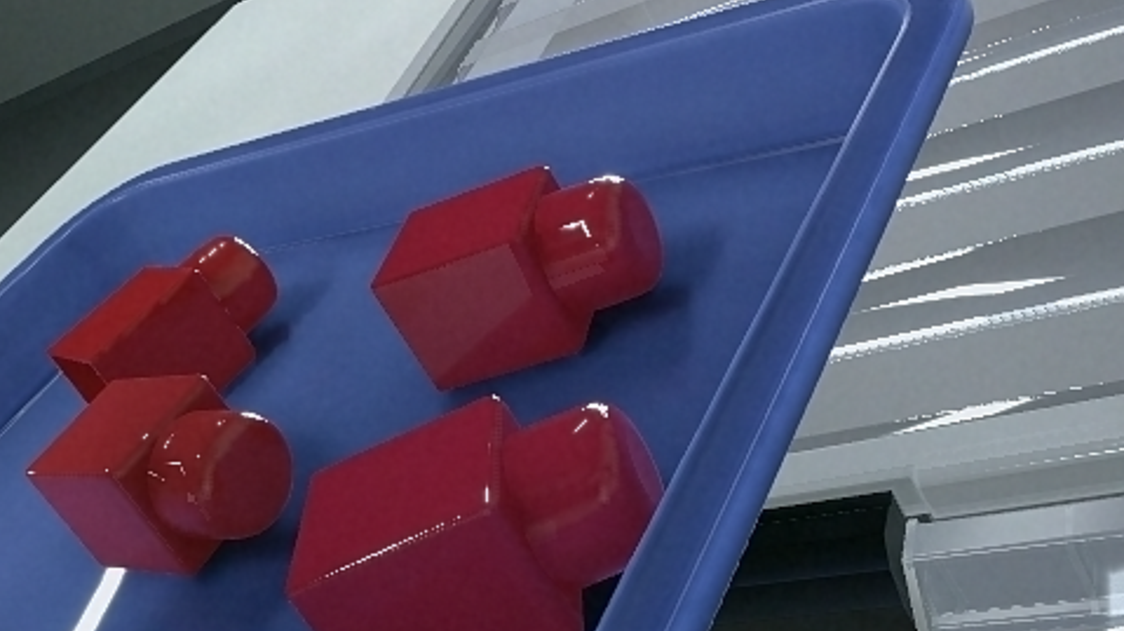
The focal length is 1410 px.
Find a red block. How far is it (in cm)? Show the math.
Pixel: (407, 613)
Endpoints: (306, 621), (654, 466)
Apparent size = √((654 - 306)² + (621 - 466)²) = 381 px
True size ≈ 6.1 cm
Depth = focal length × true size / apparent size = 1410 × 6.1 / 381 = 22.6 cm
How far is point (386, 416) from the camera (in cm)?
32.6
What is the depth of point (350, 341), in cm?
37.0
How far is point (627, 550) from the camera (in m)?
0.22
